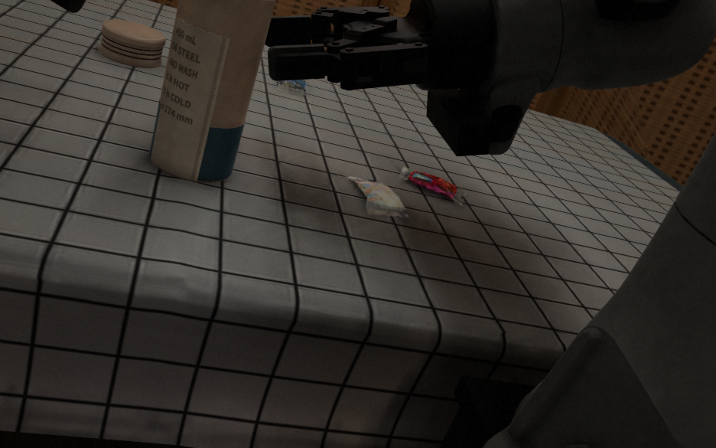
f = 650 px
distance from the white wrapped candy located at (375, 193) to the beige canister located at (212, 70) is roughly 0.179 meters
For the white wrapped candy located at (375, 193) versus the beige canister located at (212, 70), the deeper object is the white wrapped candy.
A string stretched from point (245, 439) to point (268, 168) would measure 0.229 meters.
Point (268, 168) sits 0.546 meters from the camera.
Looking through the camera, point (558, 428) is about 0.297 meters away.
